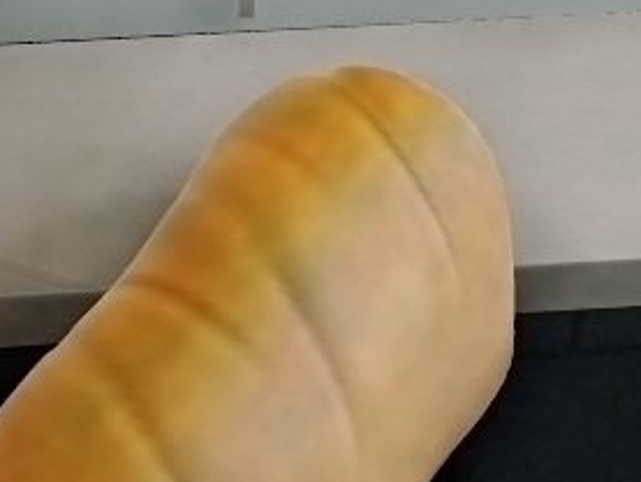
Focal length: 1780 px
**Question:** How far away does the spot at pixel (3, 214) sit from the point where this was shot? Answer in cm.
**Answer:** 17.8 centimeters

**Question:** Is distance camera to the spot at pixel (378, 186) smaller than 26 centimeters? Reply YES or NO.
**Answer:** YES

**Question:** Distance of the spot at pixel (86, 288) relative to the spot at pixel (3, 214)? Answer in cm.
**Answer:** 1.3 centimeters

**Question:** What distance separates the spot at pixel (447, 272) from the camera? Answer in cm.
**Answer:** 14.3 centimeters

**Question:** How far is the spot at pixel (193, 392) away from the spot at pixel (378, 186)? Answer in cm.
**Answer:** 2.5 centimeters

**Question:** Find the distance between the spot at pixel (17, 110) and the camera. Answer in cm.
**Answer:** 18.8 centimeters

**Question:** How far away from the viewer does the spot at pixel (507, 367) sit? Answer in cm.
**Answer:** 15.8 centimeters

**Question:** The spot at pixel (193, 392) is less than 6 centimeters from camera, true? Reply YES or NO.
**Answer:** NO

